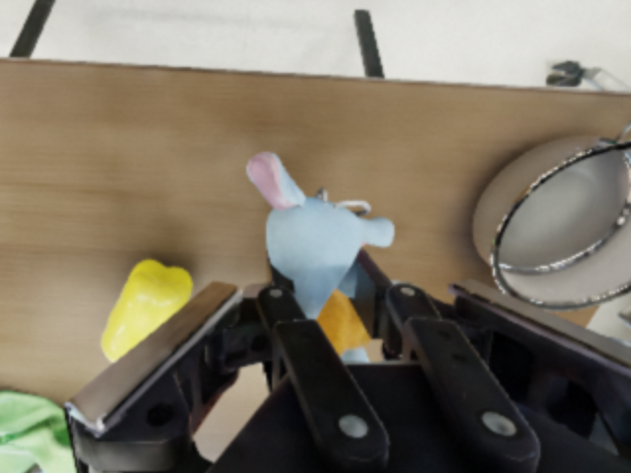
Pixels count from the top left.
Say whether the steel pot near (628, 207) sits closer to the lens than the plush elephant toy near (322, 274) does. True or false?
False.
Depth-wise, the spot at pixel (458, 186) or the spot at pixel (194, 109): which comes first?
The spot at pixel (194, 109).
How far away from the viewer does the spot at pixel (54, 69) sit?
14.9 centimeters.
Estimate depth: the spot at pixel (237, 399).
29.4 centimeters.
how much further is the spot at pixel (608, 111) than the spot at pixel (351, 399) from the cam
14.8 centimeters.
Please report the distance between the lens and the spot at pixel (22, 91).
15.0 centimeters.
